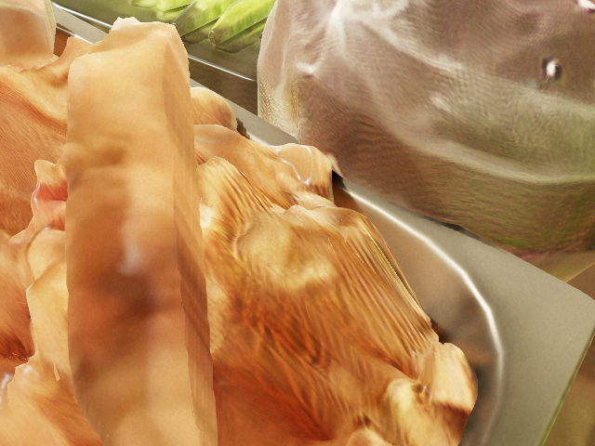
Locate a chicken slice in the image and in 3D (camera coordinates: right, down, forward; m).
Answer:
[138,123], at (-0.035, -0.022, 0.154)

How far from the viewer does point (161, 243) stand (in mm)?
129

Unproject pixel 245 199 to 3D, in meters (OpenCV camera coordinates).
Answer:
(-0.014, -0.007, 0.198)

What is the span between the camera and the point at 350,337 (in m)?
0.198

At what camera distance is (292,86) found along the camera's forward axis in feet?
0.840

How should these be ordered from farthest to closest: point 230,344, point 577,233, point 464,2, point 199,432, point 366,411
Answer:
point 577,233 → point 464,2 → point 366,411 → point 230,344 → point 199,432

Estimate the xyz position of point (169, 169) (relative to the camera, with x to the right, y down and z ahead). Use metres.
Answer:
(-0.026, -0.011, 0.146)

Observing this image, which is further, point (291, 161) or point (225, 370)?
point (291, 161)

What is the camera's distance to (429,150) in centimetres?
23.7

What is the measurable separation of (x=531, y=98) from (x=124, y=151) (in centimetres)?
13.5

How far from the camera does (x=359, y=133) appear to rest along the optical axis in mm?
246

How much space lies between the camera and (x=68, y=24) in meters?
0.321

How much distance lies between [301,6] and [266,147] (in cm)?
5.2

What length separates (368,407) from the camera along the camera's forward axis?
0.192 meters

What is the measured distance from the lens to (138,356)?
111 mm

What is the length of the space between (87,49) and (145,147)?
57 mm

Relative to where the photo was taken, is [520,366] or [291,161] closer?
[520,366]

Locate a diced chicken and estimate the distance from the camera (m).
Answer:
(311, 219), 0.209 m

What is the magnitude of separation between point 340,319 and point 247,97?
0.540 ft
